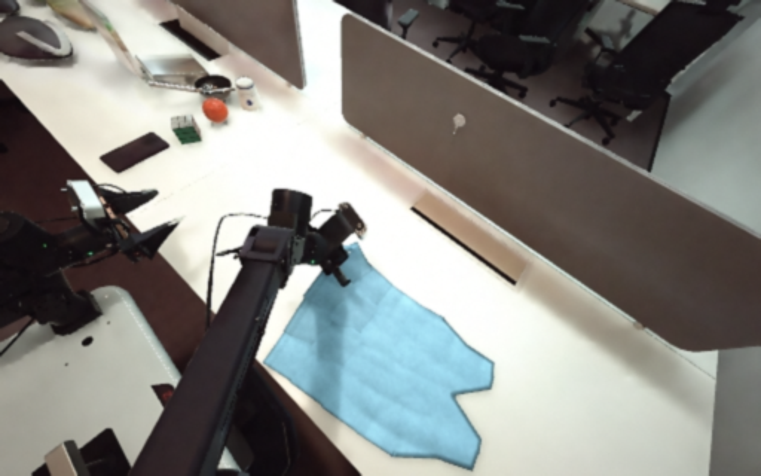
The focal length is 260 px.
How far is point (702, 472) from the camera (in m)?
0.563
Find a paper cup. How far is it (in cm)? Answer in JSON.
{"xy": [253, 100], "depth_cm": 92.3}
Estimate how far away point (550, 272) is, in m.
0.764
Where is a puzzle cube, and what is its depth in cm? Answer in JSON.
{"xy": [190, 134], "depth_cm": 81.6}
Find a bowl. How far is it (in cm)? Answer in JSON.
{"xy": [211, 88], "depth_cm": 89.9}
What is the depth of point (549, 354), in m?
0.647
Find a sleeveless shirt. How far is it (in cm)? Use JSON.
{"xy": [399, 357], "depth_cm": 59.7}
